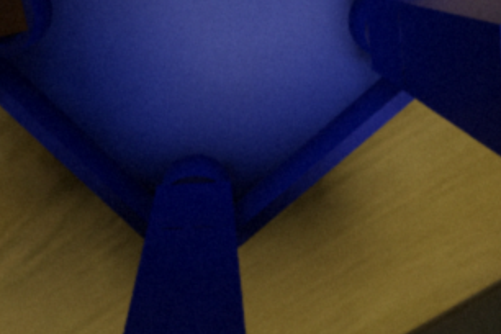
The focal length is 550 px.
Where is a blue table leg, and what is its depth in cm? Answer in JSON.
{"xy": [194, 318], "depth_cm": 13.5}
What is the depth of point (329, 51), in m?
0.235
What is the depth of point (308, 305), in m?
0.271
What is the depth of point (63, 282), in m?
0.268
